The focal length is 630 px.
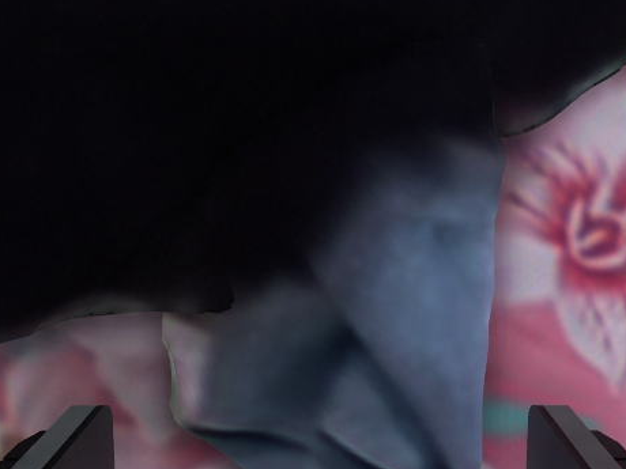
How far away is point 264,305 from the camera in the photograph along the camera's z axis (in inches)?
6.04

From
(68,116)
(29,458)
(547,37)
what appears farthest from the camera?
(547,37)

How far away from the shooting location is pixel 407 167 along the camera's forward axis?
0.142 metres

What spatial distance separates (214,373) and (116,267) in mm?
35

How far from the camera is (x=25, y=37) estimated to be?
0.377 ft

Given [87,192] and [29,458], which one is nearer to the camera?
[29,458]

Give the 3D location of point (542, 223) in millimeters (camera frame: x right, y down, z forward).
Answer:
(58, -3, 156)

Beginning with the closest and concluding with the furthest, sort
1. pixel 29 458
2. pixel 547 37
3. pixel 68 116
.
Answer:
pixel 29 458 → pixel 68 116 → pixel 547 37

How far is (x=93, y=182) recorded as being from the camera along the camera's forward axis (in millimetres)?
139

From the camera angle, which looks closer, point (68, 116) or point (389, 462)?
point (68, 116)

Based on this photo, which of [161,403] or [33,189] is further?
[161,403]

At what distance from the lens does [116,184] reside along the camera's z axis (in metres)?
0.142

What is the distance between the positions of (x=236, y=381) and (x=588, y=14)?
4.88 inches

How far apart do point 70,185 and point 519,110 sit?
0.106 m

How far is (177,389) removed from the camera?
0.156m

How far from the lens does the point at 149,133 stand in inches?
5.47

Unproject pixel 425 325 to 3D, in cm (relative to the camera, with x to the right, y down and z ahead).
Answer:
(2.6, 2.1, 14.4)

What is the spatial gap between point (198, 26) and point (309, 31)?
0.024 m

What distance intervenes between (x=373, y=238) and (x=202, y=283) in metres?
0.044

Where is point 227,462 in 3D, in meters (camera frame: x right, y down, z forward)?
(-0.022, 0.058, 0.165)

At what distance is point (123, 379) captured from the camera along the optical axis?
0.163 m

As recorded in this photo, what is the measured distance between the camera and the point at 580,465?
10.2 centimetres

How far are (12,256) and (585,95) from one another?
0.139 meters
